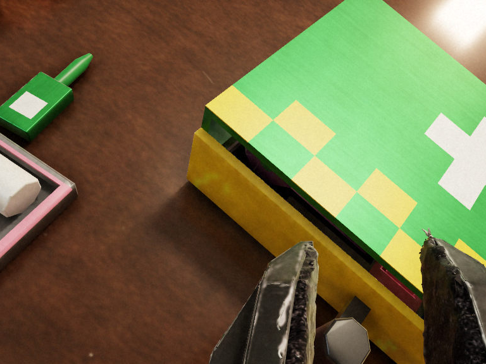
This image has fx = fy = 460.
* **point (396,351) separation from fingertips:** 8 centimetres
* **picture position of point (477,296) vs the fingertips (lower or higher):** lower
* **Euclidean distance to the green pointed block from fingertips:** 15 centimetres
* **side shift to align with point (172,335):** left by 7 centimetres
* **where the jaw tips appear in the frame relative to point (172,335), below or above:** above
